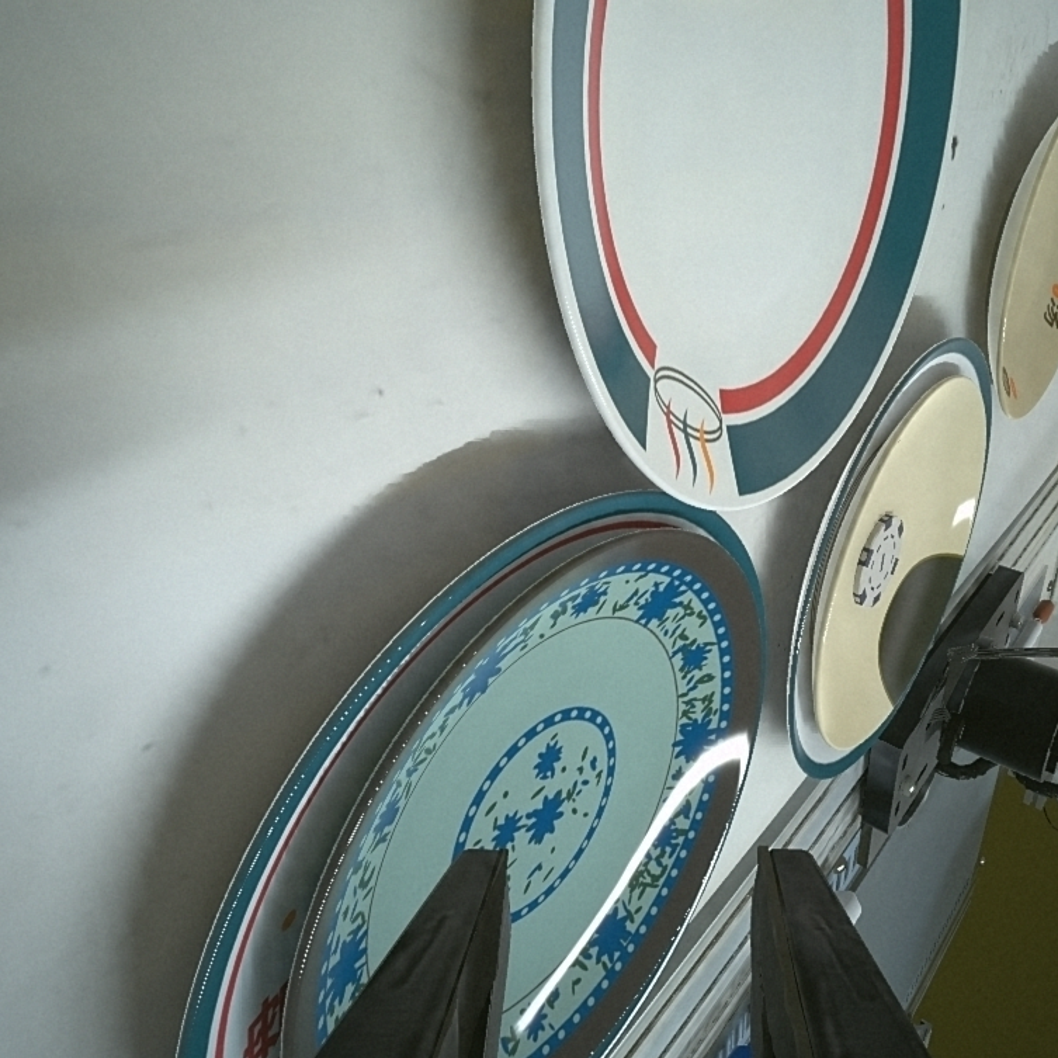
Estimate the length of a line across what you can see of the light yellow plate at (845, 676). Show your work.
Actual size ≈ 14.9 cm
Edges: (832, 747), (956, 375)
Apparent size = √((956 − 832)² + (747 − 375)²) = 392 px
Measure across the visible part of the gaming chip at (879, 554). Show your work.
Actual size ≈ 3.8 cm
Edges: (863, 606), (893, 514)
Apparent size = √((893 − 863)² + (606 − 514)²) = 97 px
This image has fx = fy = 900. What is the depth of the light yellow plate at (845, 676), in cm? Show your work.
Depth = focal length × actual size ÷ apparent size = 900 × 14.9 ÷ 392 = 34.2 cm
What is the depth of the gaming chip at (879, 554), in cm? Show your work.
Depth = focal length × actual size ÷ apparent size = 900 × 3.8 ÷ 97 = 35.3 cm
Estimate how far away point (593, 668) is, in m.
0.213
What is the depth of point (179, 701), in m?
0.138
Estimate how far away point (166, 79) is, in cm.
11.2
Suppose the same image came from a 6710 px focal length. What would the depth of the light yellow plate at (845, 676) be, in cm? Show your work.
Depth = focal length × actual size ÷ apparent size = 6710 × 14.9 ÷ 392 = 255.0 cm
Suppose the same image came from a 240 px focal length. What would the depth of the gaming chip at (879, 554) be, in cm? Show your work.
Depth = focal length × actual size ÷ apparent size = 240 × 3.8 ÷ 97 = 9.4 cm
